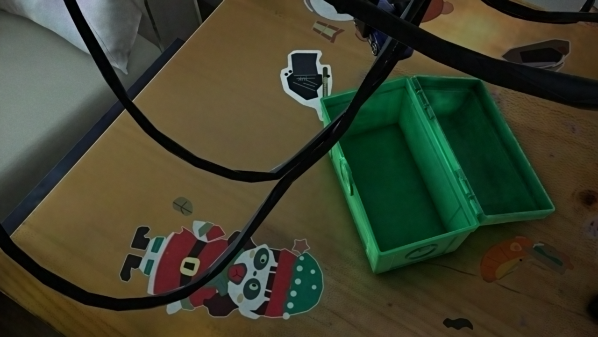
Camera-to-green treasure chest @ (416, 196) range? Approx. 49.3 cm.
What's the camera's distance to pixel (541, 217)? Approx. 45.6 cm.
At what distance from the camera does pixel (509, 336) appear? Approx. 43.7 cm.
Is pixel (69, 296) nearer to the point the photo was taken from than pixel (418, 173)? Yes.
